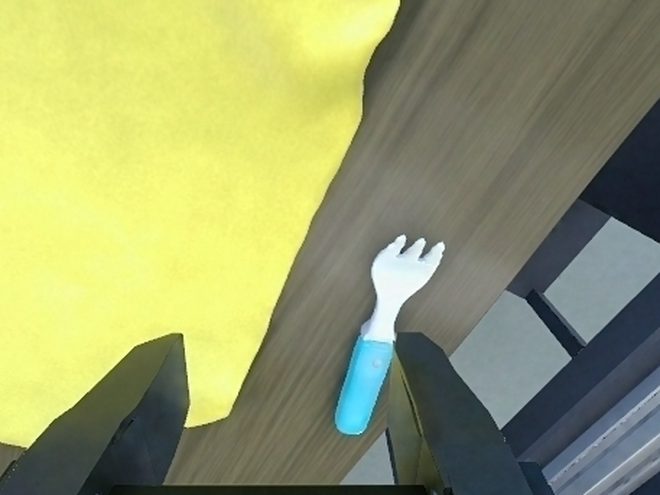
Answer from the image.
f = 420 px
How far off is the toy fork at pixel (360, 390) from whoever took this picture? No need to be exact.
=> 17 centimetres.
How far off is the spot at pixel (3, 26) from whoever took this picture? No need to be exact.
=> 11 centimetres.
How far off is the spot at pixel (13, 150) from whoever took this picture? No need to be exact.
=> 13 centimetres.
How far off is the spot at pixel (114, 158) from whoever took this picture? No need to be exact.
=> 13 centimetres.
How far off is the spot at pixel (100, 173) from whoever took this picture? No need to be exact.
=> 13 centimetres.
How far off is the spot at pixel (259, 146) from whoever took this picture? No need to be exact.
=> 13 centimetres.
